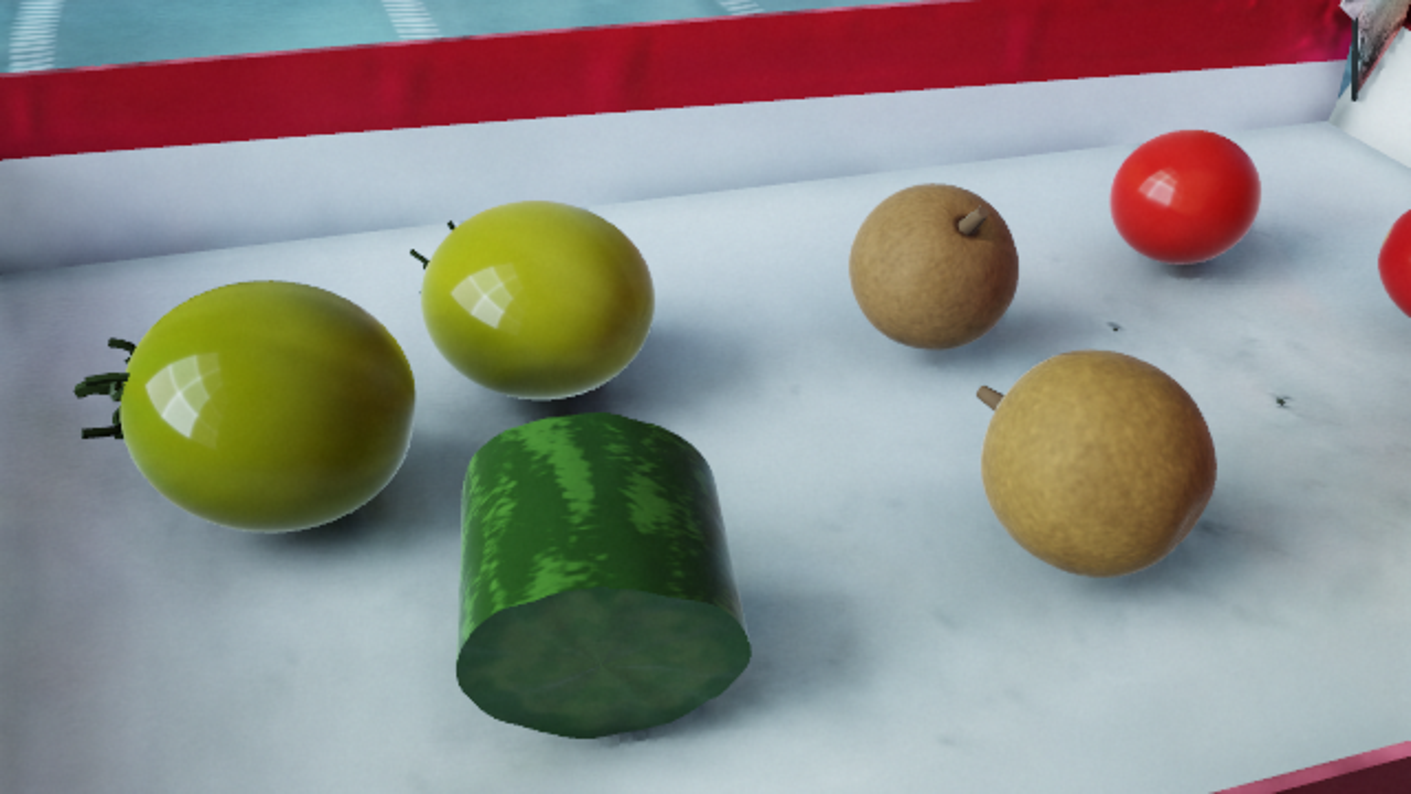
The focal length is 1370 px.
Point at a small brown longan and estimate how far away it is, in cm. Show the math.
Position in the image: (933, 245)
Endpoints: (849, 266), (1018, 266)
Size in pixels = 1018 - 849 = 169 px
Real size ~ 2.6 cm
Depth = focal length * real size / size in pixels = 1370 * 2.6 / 169 = 21.1 cm
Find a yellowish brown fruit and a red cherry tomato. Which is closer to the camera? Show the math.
Yellowish brown fruit: at (1094, 448), depth ~ 16.3 cm
Red cherry tomato: at (1187, 175), depth ~ 24.0 cm
Comparison: 16.3 < 24.0
Closer to the camera: yellowish brown fruit
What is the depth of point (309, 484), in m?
0.165
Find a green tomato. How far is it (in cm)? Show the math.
Position in the image: (237, 411)
Endpoints: (155, 324), (383, 489)
Size in pixels = sqrt((383 - 155)**2 + (489 - 324)**2) = 281 px
Real size ~ 3.4 cm
Depth = focal length * real size / size in pixels = 1370 * 3.4 / 281 = 16.6 cm
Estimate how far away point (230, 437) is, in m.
0.161
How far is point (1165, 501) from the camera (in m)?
0.163
